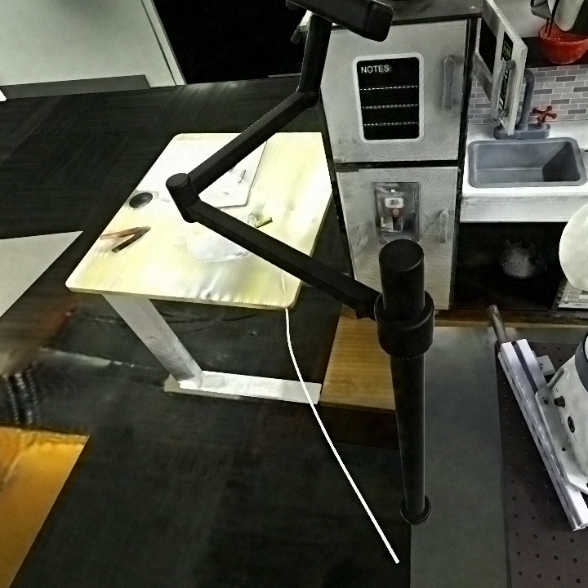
quick check: the surface at (x=550, y=467) or the sink basin seen at (x=555, y=152) closer to cam?
Answer: surface at (x=550, y=467)
I need to know which of the surface at (x=500, y=151) and the surface at (x=403, y=55) is farther from the camera.
Answer: surface at (x=500, y=151)
Answer this for the image: the surface at (x=483, y=149) closer to the camera than the surface at (x=359, y=95)?
Answer: no
